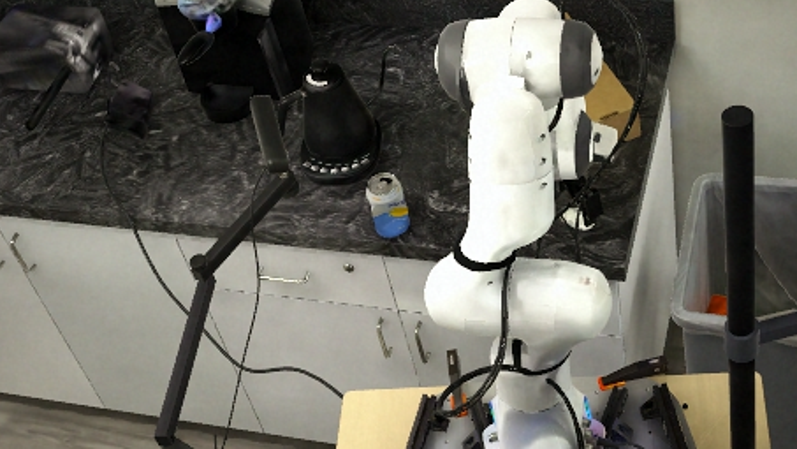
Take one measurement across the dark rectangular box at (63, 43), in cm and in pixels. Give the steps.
Real span ≈ 26.7 cm
Edge pixels: (0, 80), (104, 21)
Span in the image = √((104 - 0)² + (80 - 21)²) = 120 px
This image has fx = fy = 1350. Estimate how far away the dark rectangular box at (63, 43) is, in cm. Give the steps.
Depth = focal length × real span / span in the image = 1350 × 26.7 / 120 = 300.4 cm
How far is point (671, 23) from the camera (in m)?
2.700
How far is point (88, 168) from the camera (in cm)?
278.1
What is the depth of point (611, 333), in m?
2.522
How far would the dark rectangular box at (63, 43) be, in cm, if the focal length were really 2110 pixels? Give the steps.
Depth = focal length × real span / span in the image = 2110 × 26.7 / 120 = 469.5 cm
